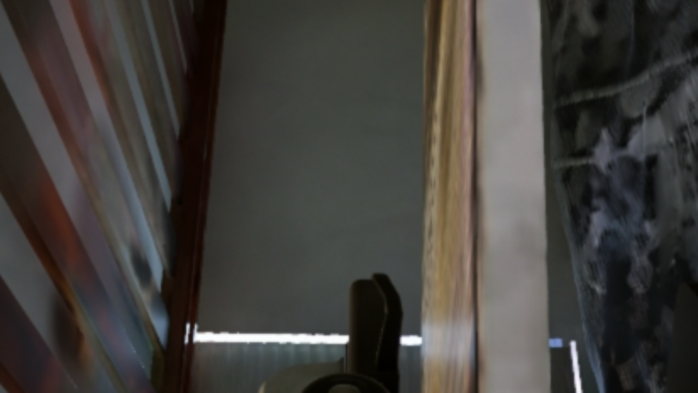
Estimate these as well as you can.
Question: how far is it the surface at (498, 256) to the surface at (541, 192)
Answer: 0.015 m

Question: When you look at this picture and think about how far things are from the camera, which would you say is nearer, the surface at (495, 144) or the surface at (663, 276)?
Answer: The surface at (495, 144)

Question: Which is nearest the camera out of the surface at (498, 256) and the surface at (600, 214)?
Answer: The surface at (498, 256)

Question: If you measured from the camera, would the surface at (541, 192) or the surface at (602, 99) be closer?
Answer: The surface at (541, 192)

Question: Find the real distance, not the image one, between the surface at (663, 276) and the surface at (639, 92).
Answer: 0.258 m

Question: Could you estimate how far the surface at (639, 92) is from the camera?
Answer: 1.279 m

